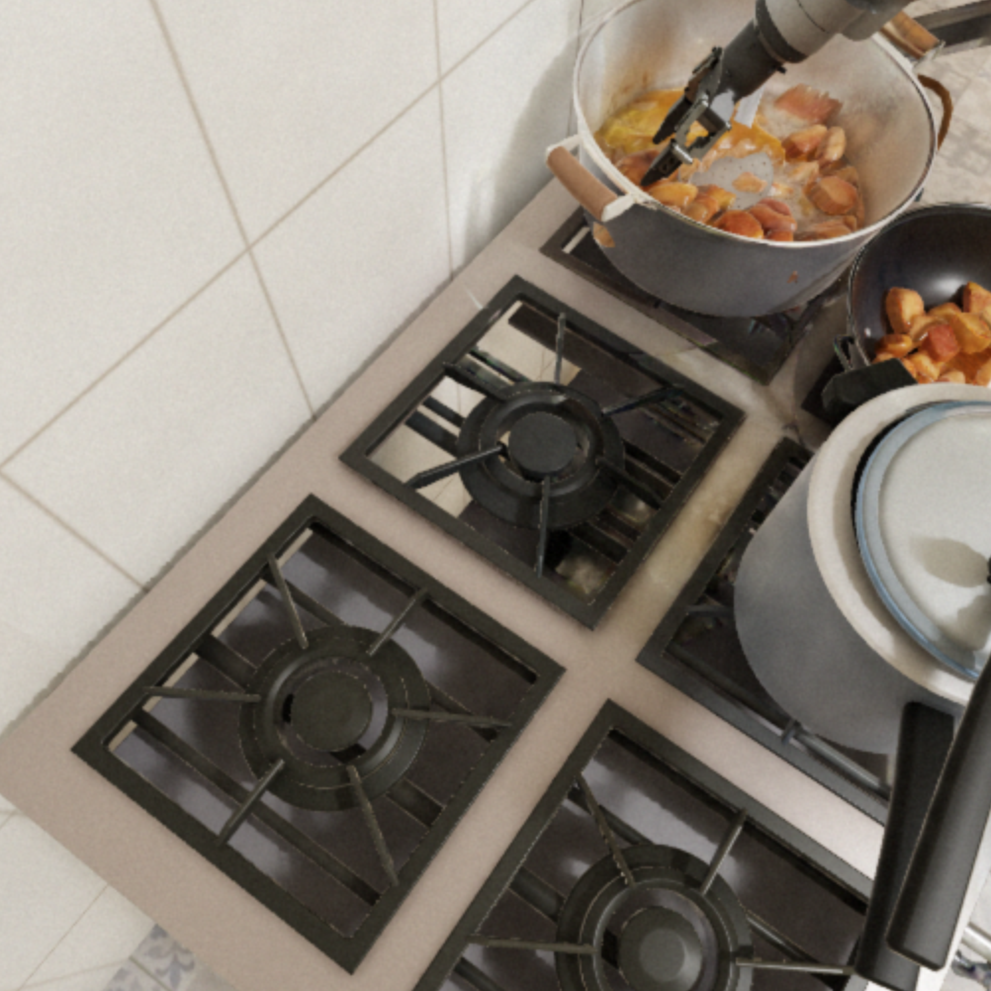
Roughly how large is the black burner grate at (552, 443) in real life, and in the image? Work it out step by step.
Actual span ≈ 30.5 cm
Edge pixels: (431, 361), (669, 522)
Span in pixels = √((669 - 431)² + (522 - 361)²) = 287 px
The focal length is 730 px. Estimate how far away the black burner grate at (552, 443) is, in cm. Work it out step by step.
Distance = focal length · actual span / span in pixels = 730 · 30.5 / 287 = 77.6 cm
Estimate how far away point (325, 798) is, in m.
0.651
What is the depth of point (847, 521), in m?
0.516
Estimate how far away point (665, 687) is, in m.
0.686
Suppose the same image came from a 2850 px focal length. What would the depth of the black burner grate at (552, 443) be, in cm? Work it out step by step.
Distance = focal length · actual span / span in pixels = 2850 · 30.5 / 287 = 302.9 cm
